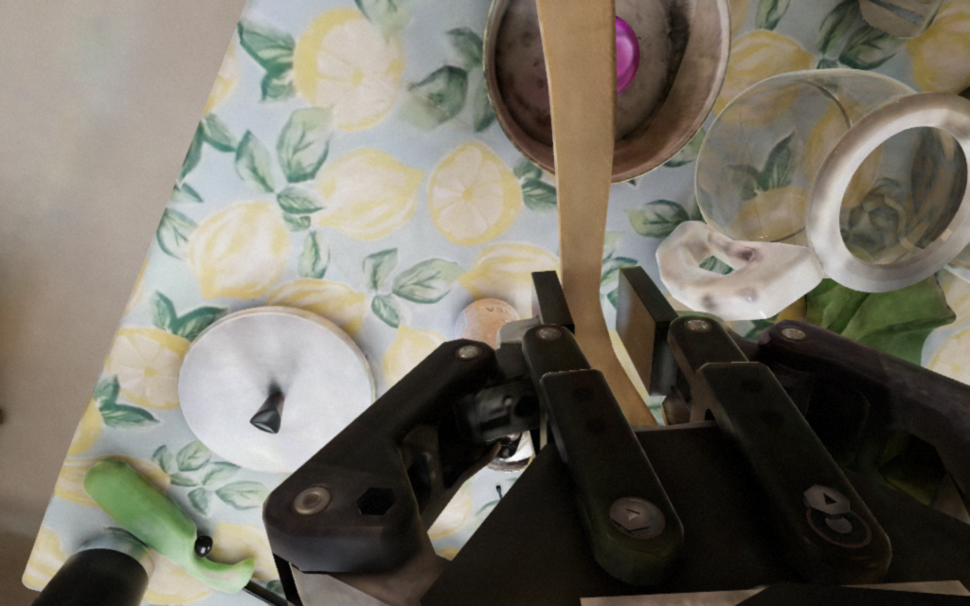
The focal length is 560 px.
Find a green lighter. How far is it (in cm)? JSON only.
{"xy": [152, 520], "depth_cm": 48.8}
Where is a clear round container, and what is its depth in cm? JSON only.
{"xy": [813, 216], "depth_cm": 32.9}
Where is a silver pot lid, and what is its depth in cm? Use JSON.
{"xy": [269, 379], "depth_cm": 44.8}
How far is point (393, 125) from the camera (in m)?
0.410
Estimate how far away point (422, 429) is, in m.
0.103
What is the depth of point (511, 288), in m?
0.469
